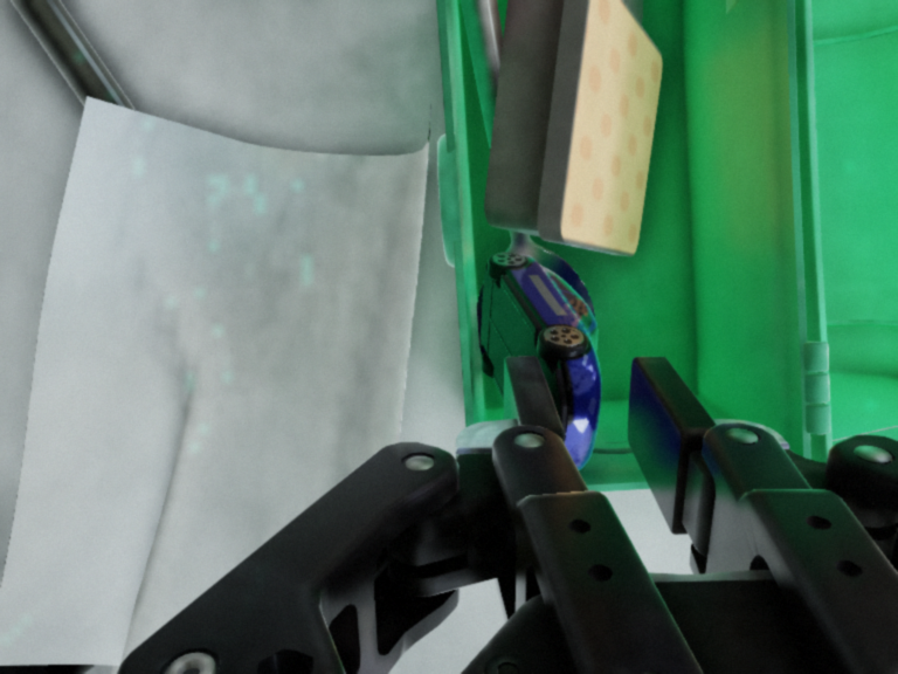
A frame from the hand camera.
Please report the up or down distance, in the wrist camera image, between the gripper's pointing line and the rectangular block at (588, 205). (in inches) Use signs: + is down.

-1.5

In order to align with the spot at pixel (465, 283), should the arm translate left or right?

left

Find the left/right offset of the rectangular block at (588, 205) relative to the tips of the gripper. (in inches) Positive means right.

0.1

Lateral offset, tool tip to the spot at pixel (60, 84) (inches)? Use signs: + is right.

-5.8

What distance is the spot at pixel (571, 304) from the robot's fingertips (inches)?

1.1

How far is the rectangular block at (588, 205) beyond where the jaws currently end, along the gripper axis (inches)?

0.9

how far in front of the tool tip is the spot at pixel (465, 283), along the approach
(in inches)

0.6

